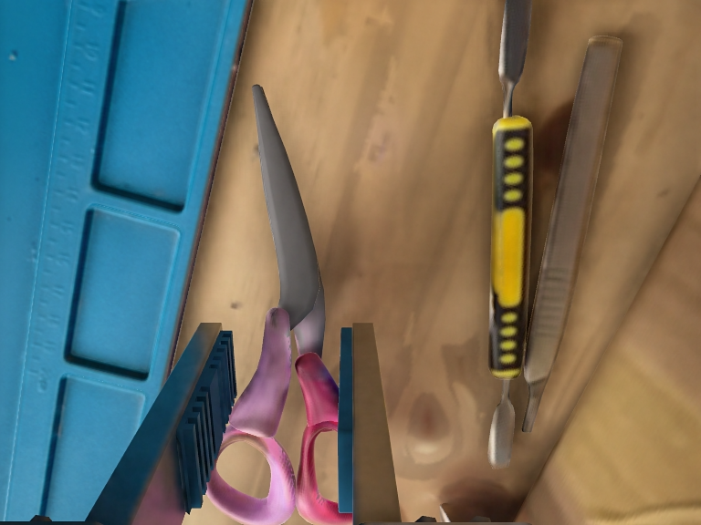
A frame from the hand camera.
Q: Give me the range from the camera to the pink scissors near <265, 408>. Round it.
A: 0.17 m
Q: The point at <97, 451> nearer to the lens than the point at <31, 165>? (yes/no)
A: no
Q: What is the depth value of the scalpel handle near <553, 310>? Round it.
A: 0.18 m
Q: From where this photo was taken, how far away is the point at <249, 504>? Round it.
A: 0.18 m
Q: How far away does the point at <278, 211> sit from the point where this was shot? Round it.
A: 0.15 m
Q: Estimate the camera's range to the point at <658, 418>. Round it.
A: 0.16 m
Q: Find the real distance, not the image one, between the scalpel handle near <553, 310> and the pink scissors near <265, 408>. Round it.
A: 0.09 m
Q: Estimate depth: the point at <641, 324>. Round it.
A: 0.18 m
